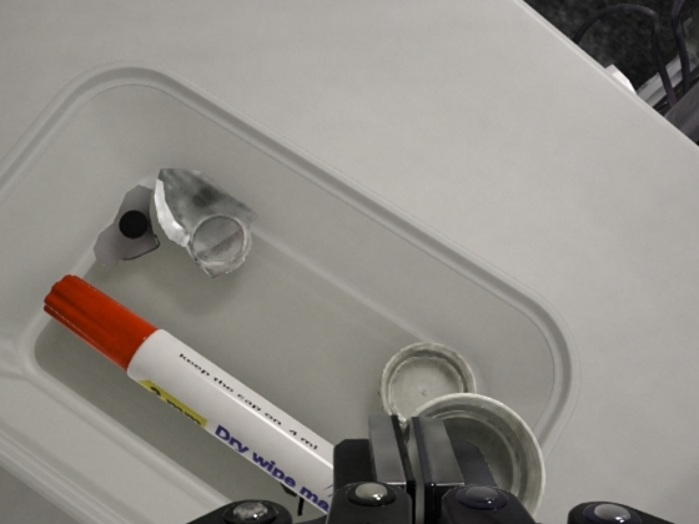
Operator: how far the marker at (301, 468) from gripper fingers
Use centimetres.
Robot: That's about 7.4 cm.
Operator: Compute the distance from the fingertips to the grey packaging scrap at (194, 215). Use centimetres.
Robot: The fingertips are 12.7 cm from the grey packaging scrap at (194, 215).
